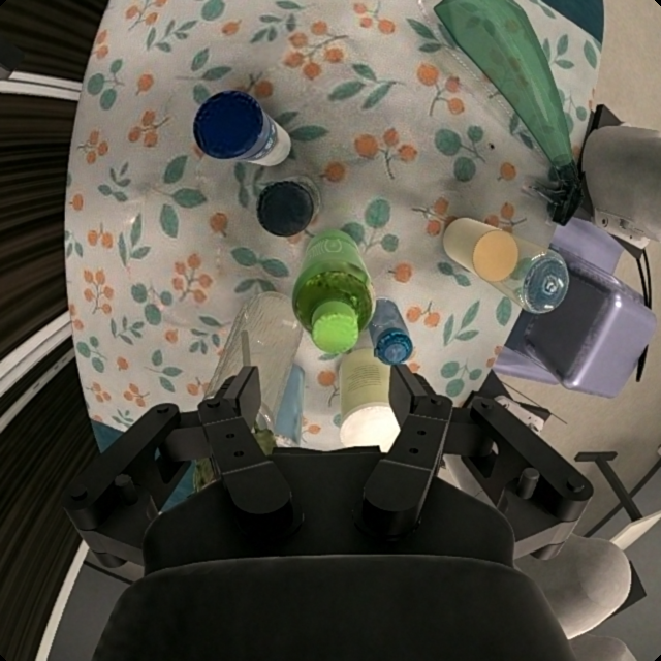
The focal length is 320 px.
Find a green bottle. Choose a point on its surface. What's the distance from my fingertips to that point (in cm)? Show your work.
Where the fingertips would meet: at (324, 384), depth ≈ 15.3 cm
Green bottle: at (328, 280), depth ≈ 21.1 cm
Ahead = object depth - fingertip depth = 21.1 - 15.3 = 5.8 cm
Right of the fingertips ≈ 0.2 cm
Down from the fingertips ≈ -5.9 cm
Total distance = √(ahead² + right² + down²) = √(5.8² + 0.2² + (-5.9)²) = 8.3 cm
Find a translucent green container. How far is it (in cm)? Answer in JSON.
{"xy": [507, 37], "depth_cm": 18.4}
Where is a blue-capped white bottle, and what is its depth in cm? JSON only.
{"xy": [282, 143], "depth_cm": 26.4}
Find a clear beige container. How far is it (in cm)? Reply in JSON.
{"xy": [510, 264], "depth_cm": 22.4}
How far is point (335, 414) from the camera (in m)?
0.495
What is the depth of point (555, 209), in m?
0.335
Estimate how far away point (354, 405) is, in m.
0.344
